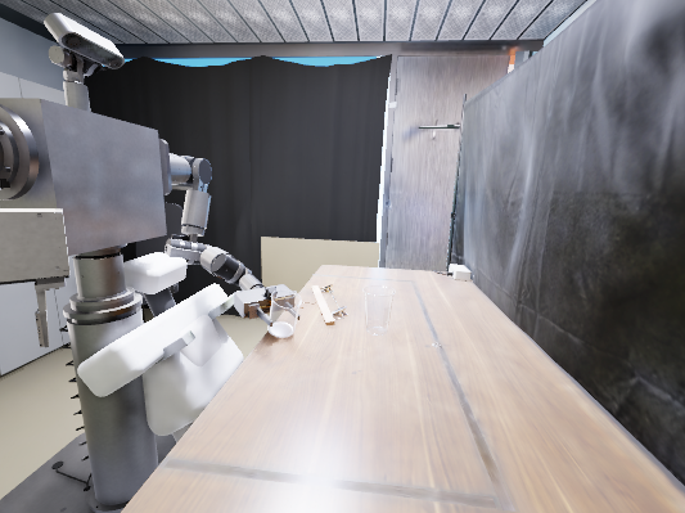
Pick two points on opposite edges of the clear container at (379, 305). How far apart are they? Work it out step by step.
Real span ≈ 14.2 cm
Edge pixels: (379, 285), (379, 335)
Span in pixels = 335 - 285 = 50 px
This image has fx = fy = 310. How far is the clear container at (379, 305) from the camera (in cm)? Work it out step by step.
Distance from the camera = focal length · real span / span in pixels = 310 · 14.2 / 50 = 88.0 cm
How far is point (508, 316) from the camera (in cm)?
103.7
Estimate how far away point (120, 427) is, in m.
0.837
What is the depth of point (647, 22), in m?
0.573
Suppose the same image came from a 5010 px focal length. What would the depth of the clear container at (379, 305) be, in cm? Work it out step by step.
Distance from the camera = focal length · real span / span in pixels = 5010 · 14.2 / 50 = 1422.8 cm
